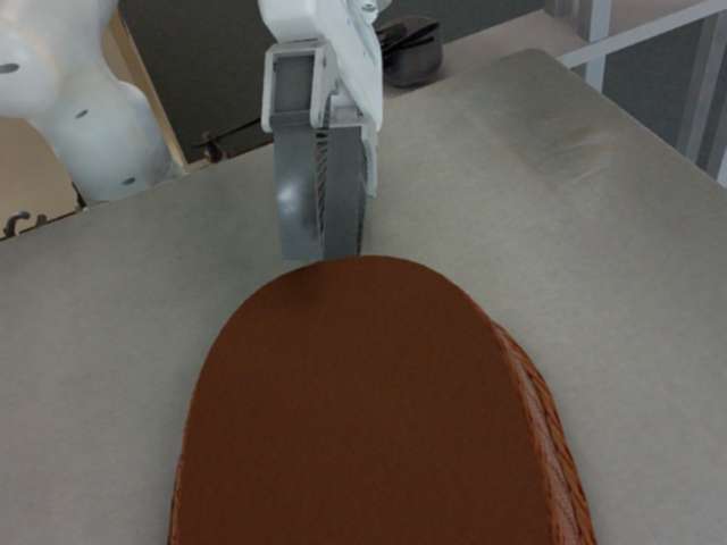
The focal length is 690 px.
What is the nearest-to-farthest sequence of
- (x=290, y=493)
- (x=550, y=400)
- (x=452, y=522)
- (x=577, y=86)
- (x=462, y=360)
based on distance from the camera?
(x=452, y=522), (x=290, y=493), (x=462, y=360), (x=550, y=400), (x=577, y=86)

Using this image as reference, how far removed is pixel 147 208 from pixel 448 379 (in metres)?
0.372

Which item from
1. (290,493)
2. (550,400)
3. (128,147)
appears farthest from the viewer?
(128,147)

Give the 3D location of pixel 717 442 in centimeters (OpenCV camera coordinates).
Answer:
(20.7, 9.9, 40.1)

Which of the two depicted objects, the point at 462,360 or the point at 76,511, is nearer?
the point at 462,360

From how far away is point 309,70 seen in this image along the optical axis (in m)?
0.416

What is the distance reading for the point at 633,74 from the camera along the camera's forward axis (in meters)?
1.957

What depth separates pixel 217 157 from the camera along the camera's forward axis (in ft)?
3.273

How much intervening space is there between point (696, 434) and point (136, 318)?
40.4 centimetres

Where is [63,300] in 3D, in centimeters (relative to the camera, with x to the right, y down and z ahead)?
(-24.9, 2.3, 56.8)

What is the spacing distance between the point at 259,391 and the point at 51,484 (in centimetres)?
17.2

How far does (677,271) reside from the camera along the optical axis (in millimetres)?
489

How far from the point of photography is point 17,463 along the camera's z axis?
1.534 feet

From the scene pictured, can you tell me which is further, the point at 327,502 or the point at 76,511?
the point at 76,511

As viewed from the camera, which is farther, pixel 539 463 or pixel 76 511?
pixel 76 511

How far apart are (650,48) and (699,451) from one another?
1.917 meters

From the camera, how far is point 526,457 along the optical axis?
0.344 metres

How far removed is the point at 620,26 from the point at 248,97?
5.251 ft

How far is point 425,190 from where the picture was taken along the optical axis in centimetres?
58.9

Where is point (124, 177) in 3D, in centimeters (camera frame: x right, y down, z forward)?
(-25.2, -10.0, 72.3)

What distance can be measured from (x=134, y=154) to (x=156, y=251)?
0.172m

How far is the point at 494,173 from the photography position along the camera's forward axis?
1.936 ft

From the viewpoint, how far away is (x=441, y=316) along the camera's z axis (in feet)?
1.352
